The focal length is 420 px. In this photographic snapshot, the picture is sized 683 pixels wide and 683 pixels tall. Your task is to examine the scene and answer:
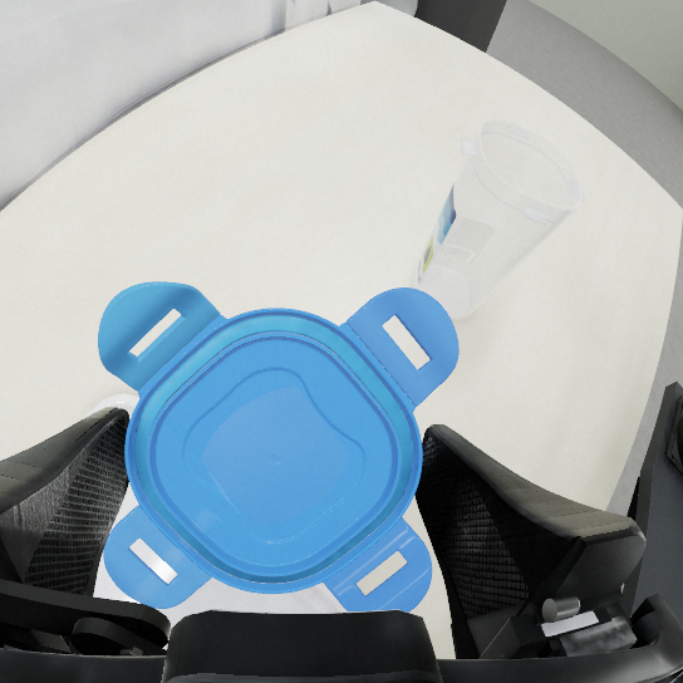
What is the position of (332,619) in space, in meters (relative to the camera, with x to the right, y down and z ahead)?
(0.000, 0.021, 0.027)

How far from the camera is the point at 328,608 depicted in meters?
0.259

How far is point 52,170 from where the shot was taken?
380mm

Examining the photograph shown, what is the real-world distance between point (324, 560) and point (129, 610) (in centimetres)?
9.2

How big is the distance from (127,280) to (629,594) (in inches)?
21.04

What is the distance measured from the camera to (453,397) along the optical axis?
346 mm

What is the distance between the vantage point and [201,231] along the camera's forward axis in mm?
370

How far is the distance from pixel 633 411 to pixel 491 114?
1.406ft

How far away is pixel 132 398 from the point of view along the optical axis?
0.948 feet

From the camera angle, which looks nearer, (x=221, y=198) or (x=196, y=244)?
(x=196, y=244)

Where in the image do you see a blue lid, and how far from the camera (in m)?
[278, 470], 0.119 m

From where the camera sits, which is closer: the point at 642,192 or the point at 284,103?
the point at 284,103

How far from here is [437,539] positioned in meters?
0.105

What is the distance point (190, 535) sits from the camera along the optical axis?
113 millimetres

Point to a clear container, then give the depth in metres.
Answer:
(526, 197), 0.219 metres

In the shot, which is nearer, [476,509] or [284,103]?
[476,509]

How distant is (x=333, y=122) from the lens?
460 mm

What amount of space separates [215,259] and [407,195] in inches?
8.25

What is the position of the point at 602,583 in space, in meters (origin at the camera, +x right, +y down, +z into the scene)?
(0.052, 0.044, 0.062)
